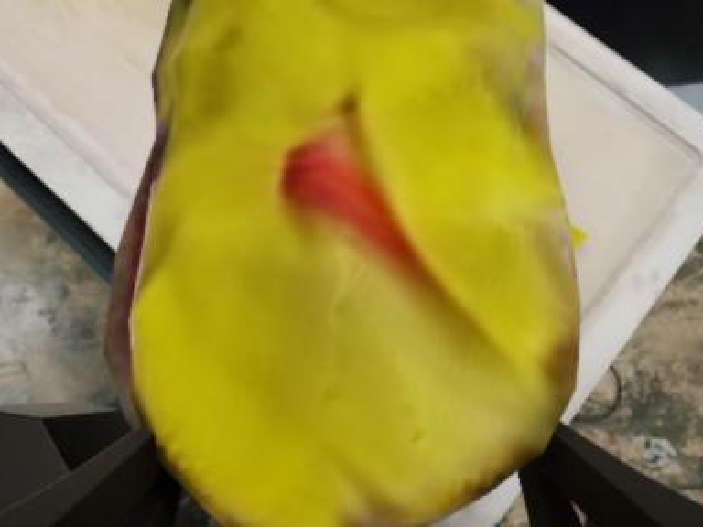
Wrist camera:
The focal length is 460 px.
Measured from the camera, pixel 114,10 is 0.209 m away.
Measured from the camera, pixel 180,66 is 0.105 m away.
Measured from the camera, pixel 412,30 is 0.110 m away.
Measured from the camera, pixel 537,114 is 0.109 m away.
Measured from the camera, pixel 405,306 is 0.086 m away.
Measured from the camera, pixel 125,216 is 0.180 m away.
